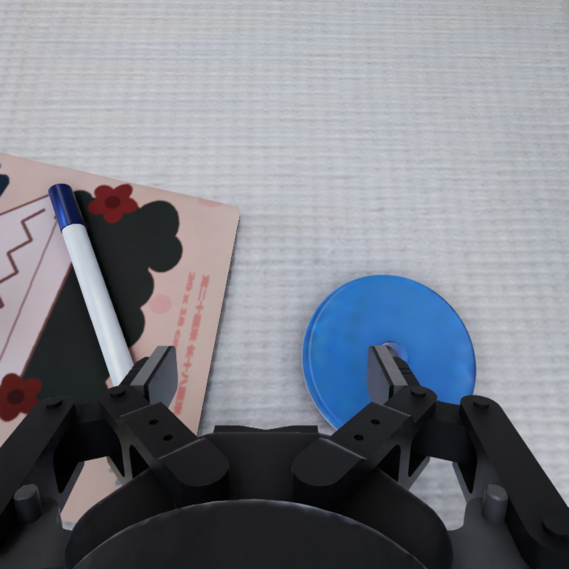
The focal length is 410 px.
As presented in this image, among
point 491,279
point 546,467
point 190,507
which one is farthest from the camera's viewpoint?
point 491,279

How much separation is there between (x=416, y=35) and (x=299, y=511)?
0.380 m

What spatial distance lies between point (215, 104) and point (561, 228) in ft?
0.874

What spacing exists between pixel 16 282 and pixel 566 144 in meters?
0.401

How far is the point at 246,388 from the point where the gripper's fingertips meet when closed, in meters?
0.068

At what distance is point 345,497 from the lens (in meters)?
0.093

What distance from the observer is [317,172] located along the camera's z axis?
11.61 inches

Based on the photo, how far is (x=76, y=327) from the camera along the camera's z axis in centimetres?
25.0

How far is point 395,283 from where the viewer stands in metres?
0.256

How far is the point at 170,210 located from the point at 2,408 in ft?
0.502

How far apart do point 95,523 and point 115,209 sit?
0.224 metres

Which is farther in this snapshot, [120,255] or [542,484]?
[120,255]

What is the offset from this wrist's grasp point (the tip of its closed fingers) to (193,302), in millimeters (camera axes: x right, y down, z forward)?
(-52, -23, 69)

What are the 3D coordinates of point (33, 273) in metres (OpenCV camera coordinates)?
(-0.158, -0.007, 0.258)

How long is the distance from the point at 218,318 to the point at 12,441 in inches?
5.81

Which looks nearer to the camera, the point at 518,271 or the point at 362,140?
the point at 518,271

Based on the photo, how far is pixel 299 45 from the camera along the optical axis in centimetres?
32.7

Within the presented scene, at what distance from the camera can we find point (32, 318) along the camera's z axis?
0.820ft

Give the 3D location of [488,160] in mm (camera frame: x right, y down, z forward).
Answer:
(152, -92, 305)

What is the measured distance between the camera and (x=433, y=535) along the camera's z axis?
0.283 feet

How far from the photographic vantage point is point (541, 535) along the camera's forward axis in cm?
8.5

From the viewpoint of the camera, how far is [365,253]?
278 mm

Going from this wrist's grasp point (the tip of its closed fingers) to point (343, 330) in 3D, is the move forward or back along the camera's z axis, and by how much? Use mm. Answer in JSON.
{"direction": "forward", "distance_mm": 56}

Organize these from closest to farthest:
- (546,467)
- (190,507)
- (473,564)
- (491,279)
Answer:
(190,507), (473,564), (546,467), (491,279)

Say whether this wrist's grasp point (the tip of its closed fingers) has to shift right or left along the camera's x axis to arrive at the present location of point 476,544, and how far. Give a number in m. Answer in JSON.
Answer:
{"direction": "right", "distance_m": 0.048}

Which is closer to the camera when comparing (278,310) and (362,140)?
(278,310)

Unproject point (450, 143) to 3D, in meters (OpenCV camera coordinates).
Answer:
(0.124, -0.106, 0.307)
